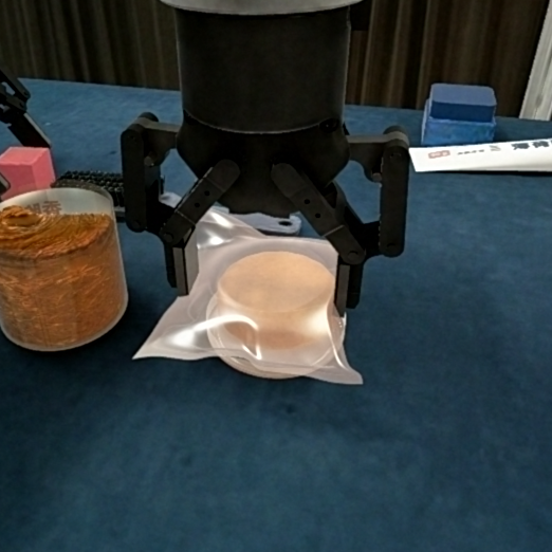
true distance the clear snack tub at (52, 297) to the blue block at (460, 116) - 42.3 cm
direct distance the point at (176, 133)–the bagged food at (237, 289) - 9.1 cm
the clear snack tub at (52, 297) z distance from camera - 30.0 cm
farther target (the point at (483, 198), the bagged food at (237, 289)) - The point at (483, 198)
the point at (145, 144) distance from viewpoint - 26.6 cm
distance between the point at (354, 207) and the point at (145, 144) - 24.2 cm
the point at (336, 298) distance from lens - 30.2 cm
